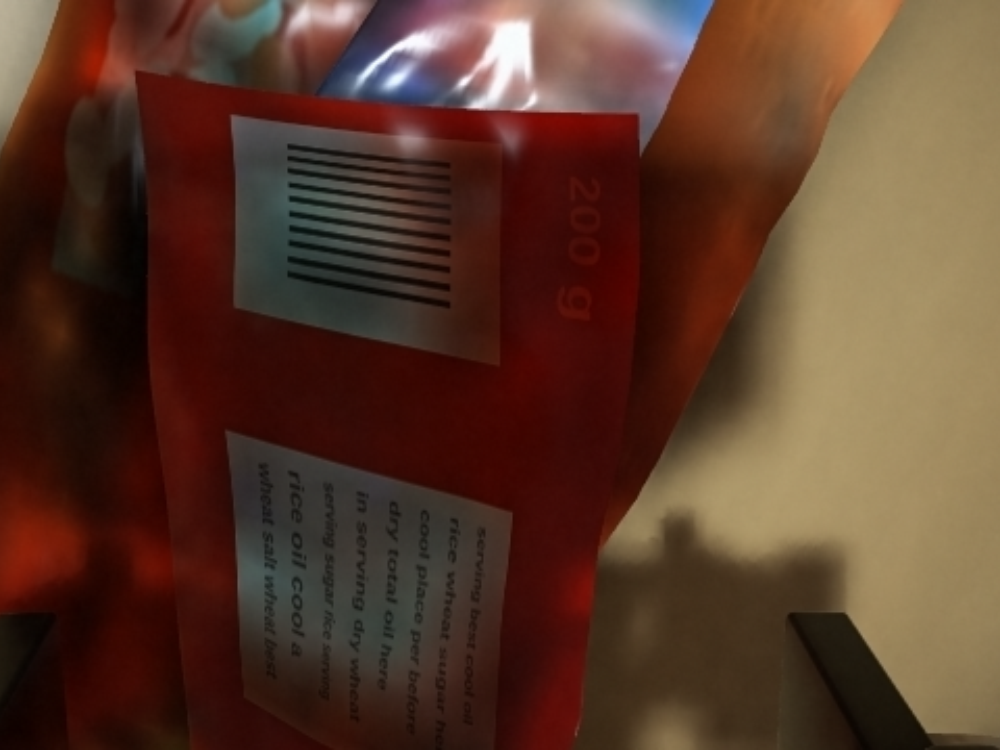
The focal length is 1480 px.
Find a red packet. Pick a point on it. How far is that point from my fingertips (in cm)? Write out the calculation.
Where the fingertips would meet: pixel (422, 648), depth ≈ 19.1 cm
Red packet: pixel (394, 448), depth ≈ 20.6 cm
Forward = object depth - fingertip depth = 20.6 - 19.1 = 1.5 cm
Right of the fingertips ≈ -0.4 cm
Down from the fingertips ≈ -2.5 cm
Distance = sqrt(forward^2 + right^2 + down^2) = sqrt(1.5^2 + (-0.4)^2 + (-2.5)^2) = 2.9 cm
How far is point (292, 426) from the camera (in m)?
0.209
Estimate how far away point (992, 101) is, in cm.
26.4
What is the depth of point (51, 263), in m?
0.224
